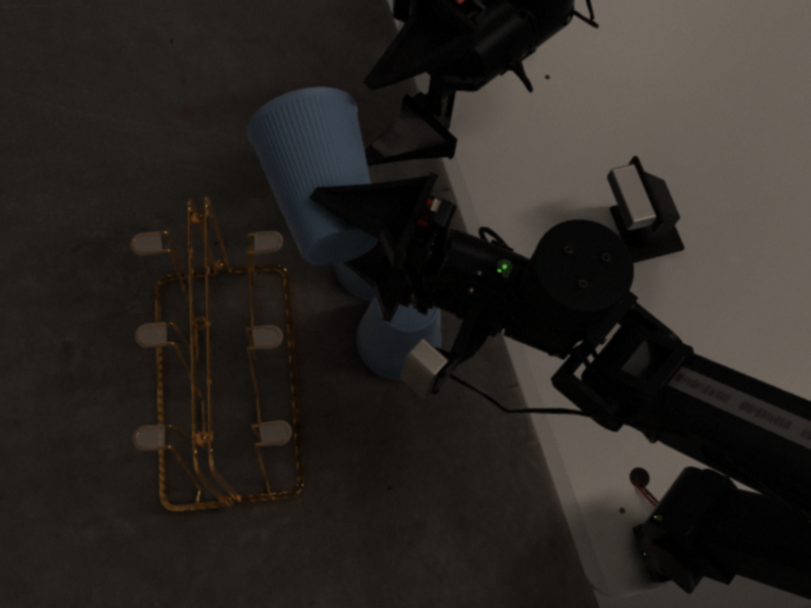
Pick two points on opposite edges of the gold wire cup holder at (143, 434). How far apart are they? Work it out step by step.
Physical size: about 25.4 cm
Edges: (201, 213), (221, 506)
Size in the image = sqrt((221 - 201)^2 + (506 - 213)^2) = 294 px
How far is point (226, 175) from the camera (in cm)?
93.5
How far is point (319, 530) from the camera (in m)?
0.821
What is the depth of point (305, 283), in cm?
90.2
